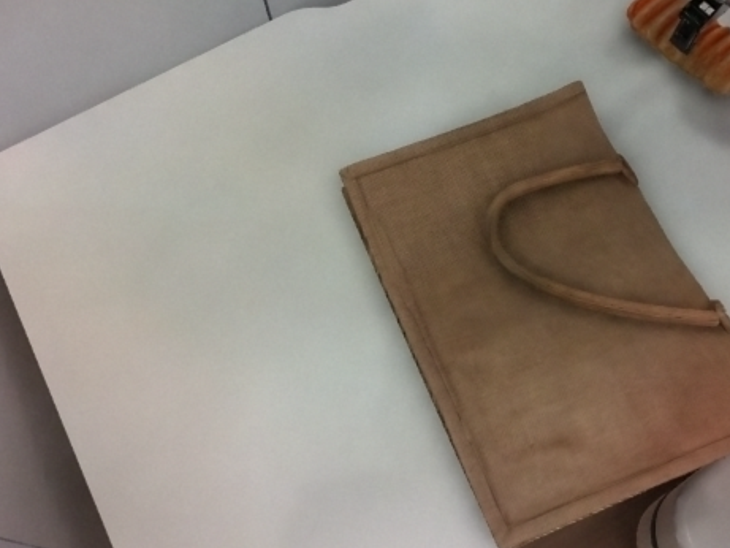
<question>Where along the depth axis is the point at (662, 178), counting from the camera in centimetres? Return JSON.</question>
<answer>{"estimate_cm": 74.2}</answer>
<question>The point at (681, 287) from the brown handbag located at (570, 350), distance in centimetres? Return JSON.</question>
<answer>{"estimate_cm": 11.4}</answer>
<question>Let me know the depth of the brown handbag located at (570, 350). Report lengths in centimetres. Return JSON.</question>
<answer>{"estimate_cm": 65.9}</answer>
